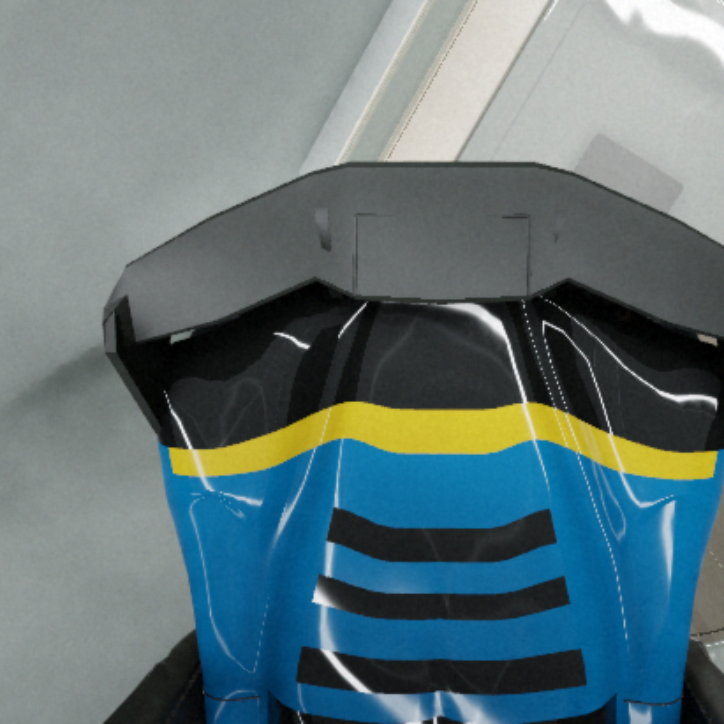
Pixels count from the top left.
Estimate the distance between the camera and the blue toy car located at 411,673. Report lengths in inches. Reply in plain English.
2.9 in, roughly.
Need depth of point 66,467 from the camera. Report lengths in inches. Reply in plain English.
Depth: 8.3 in.
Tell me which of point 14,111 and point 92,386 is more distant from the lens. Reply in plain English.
Point 92,386 is more distant.
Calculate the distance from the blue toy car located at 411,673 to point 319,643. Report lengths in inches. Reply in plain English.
0.4 in or so.
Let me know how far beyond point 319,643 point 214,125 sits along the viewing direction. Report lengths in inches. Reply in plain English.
It's 4.9 in farther away.
